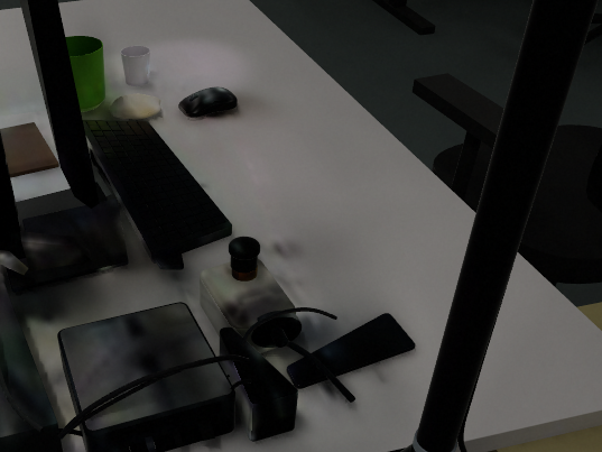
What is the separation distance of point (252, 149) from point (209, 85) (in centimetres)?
24.9

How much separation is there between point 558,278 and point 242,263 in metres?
0.814

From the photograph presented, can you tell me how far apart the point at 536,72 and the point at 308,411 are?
0.411 meters

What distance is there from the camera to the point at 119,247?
0.911 m

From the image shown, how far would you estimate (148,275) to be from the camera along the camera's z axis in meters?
0.883

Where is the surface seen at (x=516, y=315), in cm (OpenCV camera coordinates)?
(22.7, 10.1, 86.8)

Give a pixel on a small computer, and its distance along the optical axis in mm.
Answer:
(133, 398), 645 mm

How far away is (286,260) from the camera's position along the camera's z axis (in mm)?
926

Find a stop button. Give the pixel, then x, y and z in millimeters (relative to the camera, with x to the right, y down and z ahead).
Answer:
[269,317], at (-33, 89, 727)

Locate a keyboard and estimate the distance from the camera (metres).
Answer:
(167,187), 1.020 metres

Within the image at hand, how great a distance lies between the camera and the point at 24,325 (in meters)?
0.789

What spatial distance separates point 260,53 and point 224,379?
93.3 centimetres

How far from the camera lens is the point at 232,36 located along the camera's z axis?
1.556 metres

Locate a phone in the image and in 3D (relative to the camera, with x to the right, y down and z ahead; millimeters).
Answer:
(370, 337), at (69, 118, 810)

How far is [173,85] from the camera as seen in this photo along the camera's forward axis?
1347 millimetres

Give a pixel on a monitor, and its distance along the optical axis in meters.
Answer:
[67,240], 0.867 meters

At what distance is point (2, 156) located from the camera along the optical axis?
80.3 cm

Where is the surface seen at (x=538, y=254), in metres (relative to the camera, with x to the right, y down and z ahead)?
(0.404, 0.055, 1.423)

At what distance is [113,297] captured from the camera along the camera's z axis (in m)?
0.842
